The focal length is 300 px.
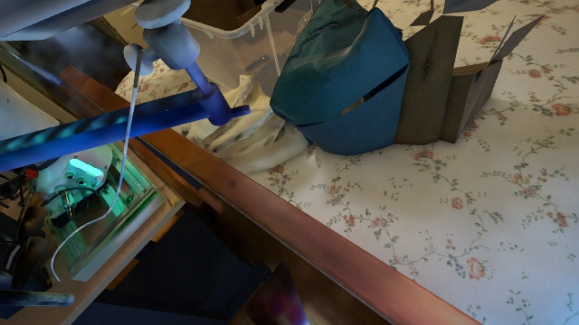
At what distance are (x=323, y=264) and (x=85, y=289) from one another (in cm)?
56.9

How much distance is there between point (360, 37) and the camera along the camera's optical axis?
409 mm

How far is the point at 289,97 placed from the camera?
0.54 metres

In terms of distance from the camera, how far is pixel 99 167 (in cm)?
75.3

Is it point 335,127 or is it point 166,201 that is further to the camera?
point 166,201

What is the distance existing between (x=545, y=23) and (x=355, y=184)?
605 millimetres

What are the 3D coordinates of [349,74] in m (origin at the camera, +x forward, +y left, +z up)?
(0.454, -0.092, 0.136)

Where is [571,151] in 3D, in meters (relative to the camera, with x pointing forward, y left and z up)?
(0.518, -0.494, 0.020)

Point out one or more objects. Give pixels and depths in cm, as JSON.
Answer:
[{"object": "teal bag", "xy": [408, 80], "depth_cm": 49.6}]

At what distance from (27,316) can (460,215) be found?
0.95 meters

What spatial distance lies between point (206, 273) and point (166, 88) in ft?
2.44

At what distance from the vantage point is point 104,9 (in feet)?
0.59

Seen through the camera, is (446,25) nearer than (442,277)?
Yes

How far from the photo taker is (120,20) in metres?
2.15

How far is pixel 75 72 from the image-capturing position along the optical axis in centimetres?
106.2

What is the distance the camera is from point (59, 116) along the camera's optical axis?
7.258ft

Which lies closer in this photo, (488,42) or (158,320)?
(488,42)

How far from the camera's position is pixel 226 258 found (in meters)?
1.22
